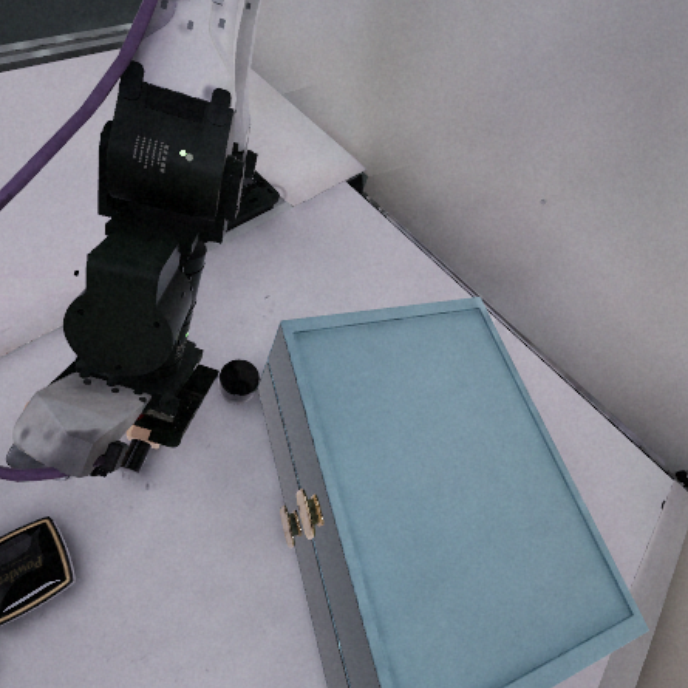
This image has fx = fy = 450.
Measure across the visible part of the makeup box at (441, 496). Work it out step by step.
Real size ≈ 27.3 cm
Opposite edges: (299, 568), (552, 440)
Apparent size = √((552 − 299)² + (568 − 440)²) = 284 px
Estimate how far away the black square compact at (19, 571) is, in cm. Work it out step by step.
Real size ≈ 6.8 cm
Opposite edges: (2, 536), (37, 607)
Apparent size = √((37 − 2)² + (607 − 536)²) = 79 px
Depth = focal length × real size ÷ apparent size = 450 × 6.8 ÷ 79 = 38.7 cm
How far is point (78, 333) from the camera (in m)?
0.243
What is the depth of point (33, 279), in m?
0.531
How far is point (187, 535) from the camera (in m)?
0.450
